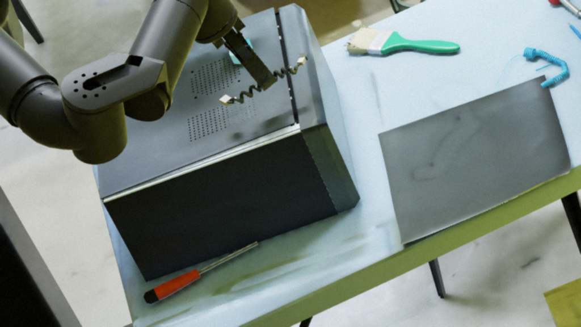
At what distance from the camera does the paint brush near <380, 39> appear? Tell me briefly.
Approximately 3.4 m.
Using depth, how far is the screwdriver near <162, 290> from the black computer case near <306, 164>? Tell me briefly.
Around 0.3 m.
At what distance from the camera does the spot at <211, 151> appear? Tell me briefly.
Somewhere near 3.1 m.
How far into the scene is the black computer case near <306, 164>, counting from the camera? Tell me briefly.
Roughly 3.1 m from the viewpoint.
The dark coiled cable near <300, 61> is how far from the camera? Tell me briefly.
3.1 m from the camera.
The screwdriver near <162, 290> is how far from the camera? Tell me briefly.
3.1 m or so.
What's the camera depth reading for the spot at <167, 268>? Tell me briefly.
It's about 3.1 m away.
